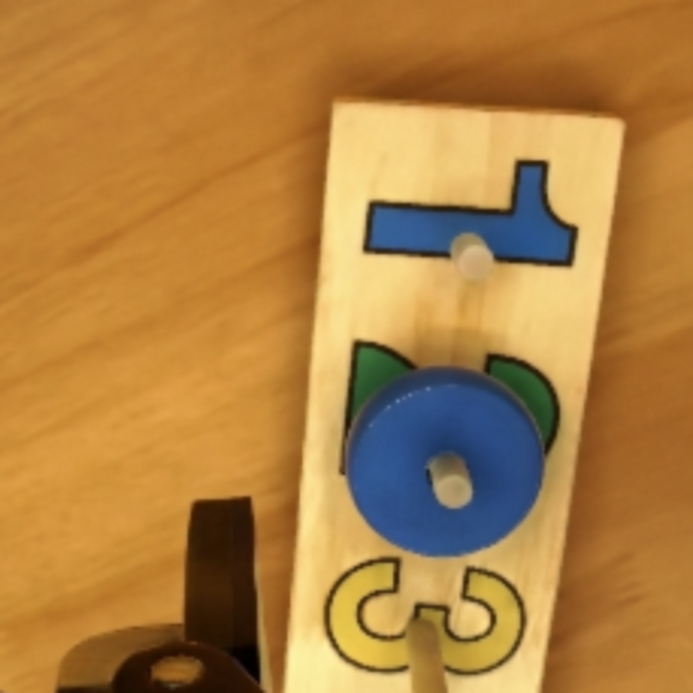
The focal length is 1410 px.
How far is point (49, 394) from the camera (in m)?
0.293
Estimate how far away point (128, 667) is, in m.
0.120
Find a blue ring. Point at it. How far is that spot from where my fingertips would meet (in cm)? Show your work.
Where the fingertips would meet: at (477, 555), depth ≈ 16.8 cm
Blue ring: at (413, 443), depth ≈ 26.8 cm
Forward = object depth - fingertip depth = 26.8 - 16.8 = 10.0 cm
Right of the fingertips ≈ 0.7 cm
Down from the fingertips ≈ -1.2 cm
Distance = √(forward² + right² + down²) = √(10.0² + 0.7² + (-1.2)²) = 10.1 cm
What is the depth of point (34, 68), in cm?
27.0
